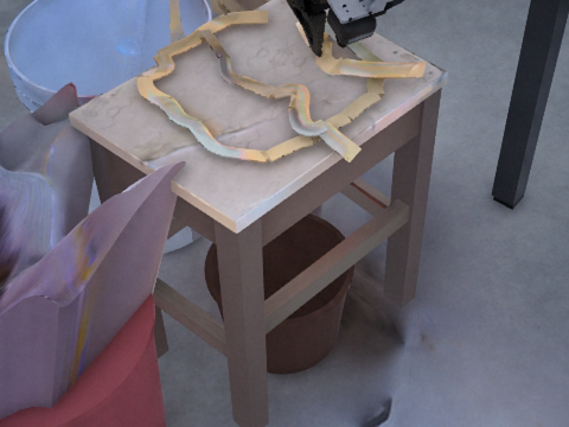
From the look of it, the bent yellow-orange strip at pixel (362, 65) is ninety-seven centimetres from the camera.
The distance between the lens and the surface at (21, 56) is one hundred twenty-seven centimetres.
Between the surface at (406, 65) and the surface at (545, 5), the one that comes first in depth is the surface at (406, 65).
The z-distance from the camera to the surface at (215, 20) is one hundred five centimetres.
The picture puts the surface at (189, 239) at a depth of one hundred forty centimetres.
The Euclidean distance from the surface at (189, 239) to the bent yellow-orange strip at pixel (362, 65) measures fifty-four centimetres.
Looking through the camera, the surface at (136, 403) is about ninety-six centimetres away.
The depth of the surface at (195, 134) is ninety-one centimetres.
